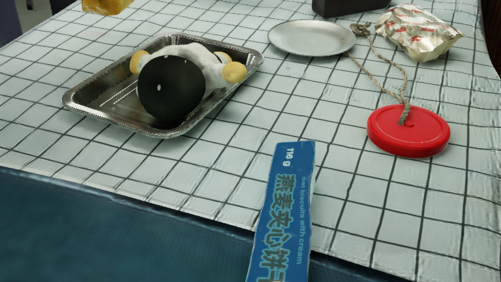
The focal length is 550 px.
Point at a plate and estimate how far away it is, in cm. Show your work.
Pixel: (308, 36)
Edge pixels: (267, 37), (356, 37)
Size in the image = 356 − 267 = 89 px
Real size ≈ 13.5 cm
Depth = focal length × real size ÷ size in the image = 550 × 13.5 ÷ 89 = 83.4 cm
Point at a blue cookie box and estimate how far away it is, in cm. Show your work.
Pixel: (281, 207)
Edge pixels: (260, 209), (311, 213)
Size in the image = √((311 − 260)² + (213 − 209)²) = 51 px
Real size ≈ 4.2 cm
Depth = focal length × real size ÷ size in the image = 550 × 4.2 ÷ 51 = 45.3 cm
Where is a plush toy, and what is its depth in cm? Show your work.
Pixel: (173, 98)
Edge pixels: (136, 88), (246, 70)
Size in the image = √((246 − 136)² + (88 − 70)²) = 111 px
Real size ≈ 12.9 cm
Depth = focal length × real size ÷ size in the image = 550 × 12.9 ÷ 111 = 63.9 cm
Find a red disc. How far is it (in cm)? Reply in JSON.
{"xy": [392, 132], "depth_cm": 62.3}
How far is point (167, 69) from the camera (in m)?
0.619
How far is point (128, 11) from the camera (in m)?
0.950
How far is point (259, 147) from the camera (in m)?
0.624
